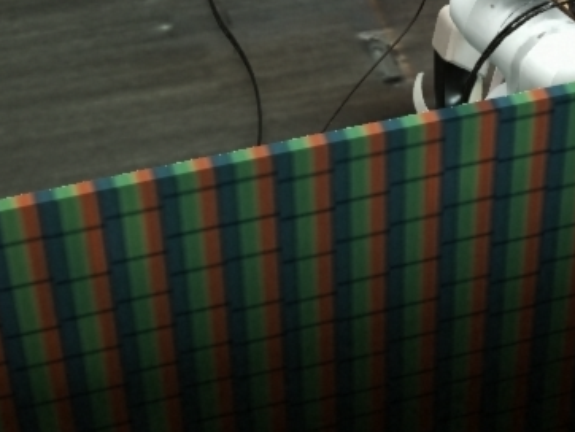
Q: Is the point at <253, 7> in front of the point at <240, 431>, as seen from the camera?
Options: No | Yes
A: No
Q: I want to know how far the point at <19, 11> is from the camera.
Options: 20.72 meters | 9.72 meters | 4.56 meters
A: 4.56 meters
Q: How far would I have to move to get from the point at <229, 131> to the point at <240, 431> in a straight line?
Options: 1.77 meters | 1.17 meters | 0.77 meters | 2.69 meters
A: 2.69 meters
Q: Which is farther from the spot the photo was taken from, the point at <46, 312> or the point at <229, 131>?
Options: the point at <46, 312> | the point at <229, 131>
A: the point at <229, 131>
